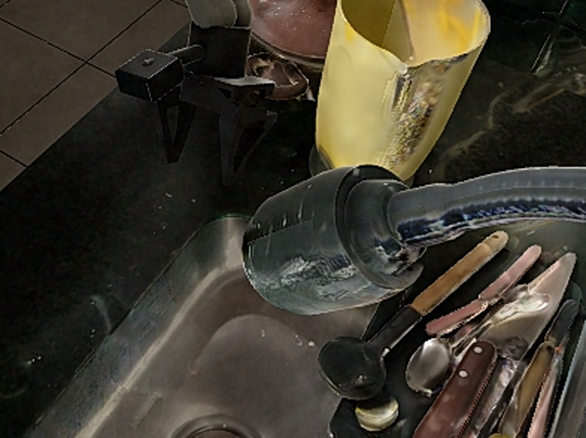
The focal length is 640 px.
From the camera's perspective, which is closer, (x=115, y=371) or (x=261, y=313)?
(x=115, y=371)

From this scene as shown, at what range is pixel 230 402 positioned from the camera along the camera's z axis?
694 mm

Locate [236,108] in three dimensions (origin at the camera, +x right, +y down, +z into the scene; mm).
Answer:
(-49, -96, 542)

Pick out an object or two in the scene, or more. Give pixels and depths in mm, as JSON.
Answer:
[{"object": "pink handled utensil", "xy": [488, 295], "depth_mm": 658}, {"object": "knife", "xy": [436, 432], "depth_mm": 559}, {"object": "pale yellow container", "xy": [394, 49], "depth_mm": 686}]

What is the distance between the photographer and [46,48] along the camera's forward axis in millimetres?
2074

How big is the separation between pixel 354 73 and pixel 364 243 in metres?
0.396

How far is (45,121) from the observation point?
1.889 metres

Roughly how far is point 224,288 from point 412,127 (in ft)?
0.971

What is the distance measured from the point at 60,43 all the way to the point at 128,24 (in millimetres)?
256

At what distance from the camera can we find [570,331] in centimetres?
65.9

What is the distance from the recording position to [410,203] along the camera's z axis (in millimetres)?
193

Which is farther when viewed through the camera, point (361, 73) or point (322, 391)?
point (322, 391)

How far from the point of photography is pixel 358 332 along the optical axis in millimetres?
731

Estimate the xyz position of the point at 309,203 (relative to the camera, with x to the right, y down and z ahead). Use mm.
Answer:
(5, -5, 207)

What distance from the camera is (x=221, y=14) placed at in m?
0.539

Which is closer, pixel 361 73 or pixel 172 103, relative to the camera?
pixel 361 73

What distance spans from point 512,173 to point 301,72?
1.970 feet

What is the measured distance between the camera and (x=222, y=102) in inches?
21.64
